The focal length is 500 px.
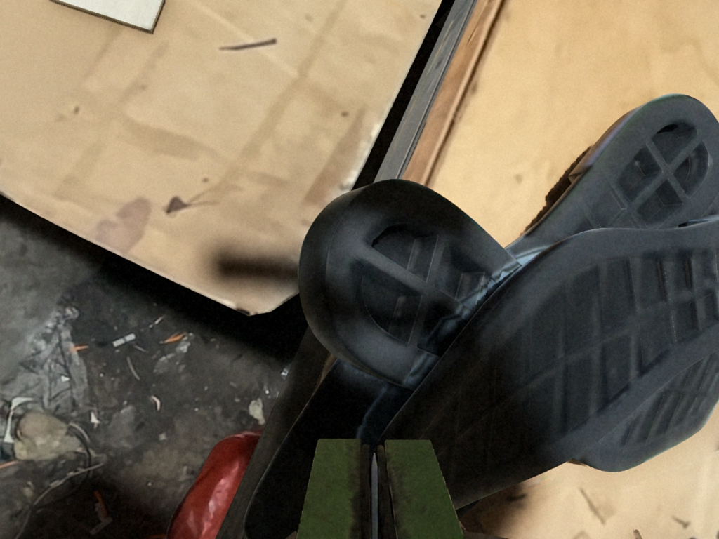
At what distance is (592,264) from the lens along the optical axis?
0.17 metres

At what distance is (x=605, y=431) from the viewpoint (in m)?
0.18

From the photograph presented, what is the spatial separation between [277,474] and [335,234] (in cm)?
7.0

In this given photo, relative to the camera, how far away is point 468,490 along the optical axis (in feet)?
0.53

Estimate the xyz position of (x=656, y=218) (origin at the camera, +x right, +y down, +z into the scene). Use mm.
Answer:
(133, -23, 225)

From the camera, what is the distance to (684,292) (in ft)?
0.62

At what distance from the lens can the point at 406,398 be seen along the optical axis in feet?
0.55

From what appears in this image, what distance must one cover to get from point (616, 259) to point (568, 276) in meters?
0.03

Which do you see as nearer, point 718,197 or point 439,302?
point 439,302

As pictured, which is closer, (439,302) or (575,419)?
(439,302)

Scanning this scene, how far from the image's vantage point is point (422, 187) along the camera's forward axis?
14.8cm

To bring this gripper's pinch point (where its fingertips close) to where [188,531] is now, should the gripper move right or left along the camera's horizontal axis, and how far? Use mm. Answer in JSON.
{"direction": "left", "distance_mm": 212}

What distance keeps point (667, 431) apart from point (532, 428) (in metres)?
0.12

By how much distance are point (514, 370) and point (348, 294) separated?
59 millimetres

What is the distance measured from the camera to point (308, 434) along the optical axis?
0.15 m

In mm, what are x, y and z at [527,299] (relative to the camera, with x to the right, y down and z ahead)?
(49, 9, 147)

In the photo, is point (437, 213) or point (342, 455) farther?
point (437, 213)

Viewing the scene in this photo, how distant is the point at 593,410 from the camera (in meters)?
0.18

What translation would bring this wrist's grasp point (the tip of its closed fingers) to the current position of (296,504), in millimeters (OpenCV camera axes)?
(-20, 29, 63)

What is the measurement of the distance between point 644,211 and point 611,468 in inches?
4.48

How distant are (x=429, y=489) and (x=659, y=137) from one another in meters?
0.23

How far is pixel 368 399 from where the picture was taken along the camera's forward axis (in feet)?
0.53

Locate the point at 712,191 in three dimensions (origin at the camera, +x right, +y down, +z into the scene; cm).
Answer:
(15.8, -3.5, 22.5)

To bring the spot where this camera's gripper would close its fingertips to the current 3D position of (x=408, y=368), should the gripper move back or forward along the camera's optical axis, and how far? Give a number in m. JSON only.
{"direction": "forward", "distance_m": 0.063}

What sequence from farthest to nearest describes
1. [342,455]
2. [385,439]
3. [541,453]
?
[541,453] > [385,439] > [342,455]

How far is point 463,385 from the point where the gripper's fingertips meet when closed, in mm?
61

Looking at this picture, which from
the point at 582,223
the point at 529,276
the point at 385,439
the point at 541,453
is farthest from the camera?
the point at 582,223
